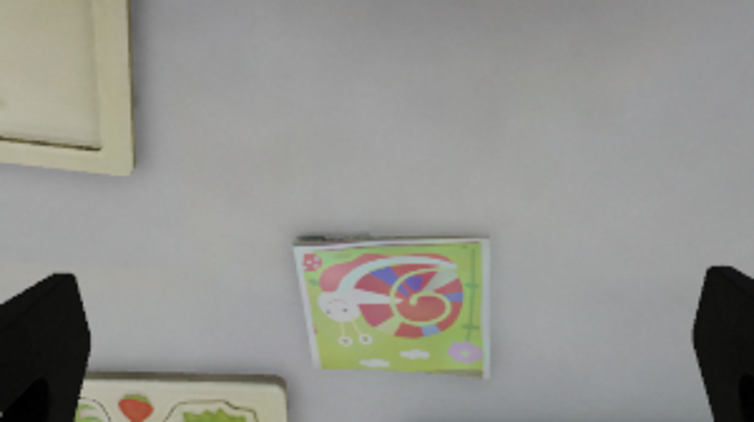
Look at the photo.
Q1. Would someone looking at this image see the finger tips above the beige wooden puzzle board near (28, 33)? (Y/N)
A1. N.

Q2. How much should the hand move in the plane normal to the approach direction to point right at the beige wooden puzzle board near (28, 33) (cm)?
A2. Shift 10.8 centimetres to the left and 1.7 centimetres down.

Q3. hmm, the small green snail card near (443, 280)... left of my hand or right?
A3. Right, no doubt.

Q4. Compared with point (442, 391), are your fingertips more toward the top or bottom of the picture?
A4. The fingertips are nearer the top of the picture than point (442, 391).

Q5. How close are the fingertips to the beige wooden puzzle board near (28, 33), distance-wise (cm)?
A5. That's about 17.4 centimetres.

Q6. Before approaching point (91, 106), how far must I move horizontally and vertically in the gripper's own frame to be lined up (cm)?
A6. The in-plane displacement from the gripper axis to point (91, 106) amounts to 9.3 centimetres to the left and 4.2 centimetres down.

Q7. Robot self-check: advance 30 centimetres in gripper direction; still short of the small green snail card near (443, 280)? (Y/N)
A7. N

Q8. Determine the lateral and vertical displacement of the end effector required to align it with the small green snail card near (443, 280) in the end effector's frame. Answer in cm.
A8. The in-plane displacement from the gripper axis to the small green snail card near (443, 280) amounts to 2.5 centimetres to the right and 11.1 centimetres down.

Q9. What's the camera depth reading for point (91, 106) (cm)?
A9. 25.7 centimetres, roughly.

